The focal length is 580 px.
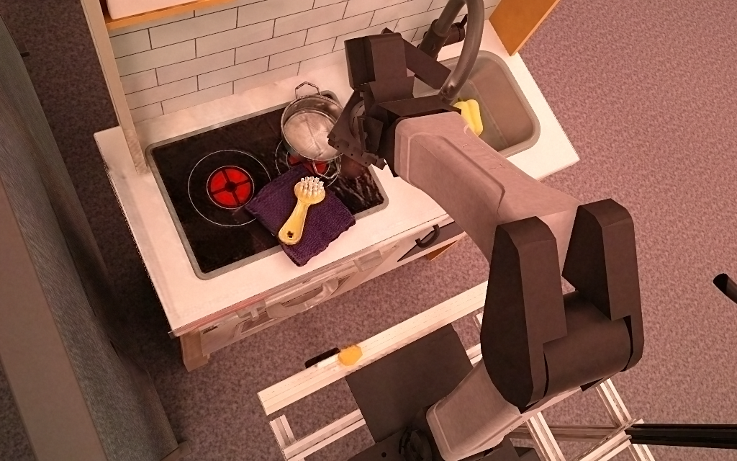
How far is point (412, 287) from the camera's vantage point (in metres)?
1.475

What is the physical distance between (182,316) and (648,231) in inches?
57.66

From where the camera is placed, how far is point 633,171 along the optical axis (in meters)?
1.770

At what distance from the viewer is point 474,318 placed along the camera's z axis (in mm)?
831

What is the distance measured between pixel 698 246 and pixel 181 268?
5.242 ft

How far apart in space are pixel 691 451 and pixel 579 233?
146.5 centimetres

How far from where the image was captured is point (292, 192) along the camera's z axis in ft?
2.515

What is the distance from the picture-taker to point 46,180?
82.5 centimetres

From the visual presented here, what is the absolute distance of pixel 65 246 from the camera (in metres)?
0.732

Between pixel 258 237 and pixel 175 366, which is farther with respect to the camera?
pixel 175 366

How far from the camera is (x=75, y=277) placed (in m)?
0.705

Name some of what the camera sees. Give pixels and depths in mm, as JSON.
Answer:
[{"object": "yellow brush", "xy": [307, 197], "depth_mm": 752}, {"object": "metal pan", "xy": [308, 133], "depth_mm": 810}]

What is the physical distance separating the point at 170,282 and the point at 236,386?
65.5 centimetres

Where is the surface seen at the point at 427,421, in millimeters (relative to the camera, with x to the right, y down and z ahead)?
(60, 194, 589)

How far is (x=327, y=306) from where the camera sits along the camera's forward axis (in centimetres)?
140.5

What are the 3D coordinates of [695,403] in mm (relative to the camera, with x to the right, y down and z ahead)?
(891, 469, 1578)

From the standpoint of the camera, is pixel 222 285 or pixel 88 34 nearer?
pixel 222 285

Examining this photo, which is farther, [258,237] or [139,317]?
[139,317]
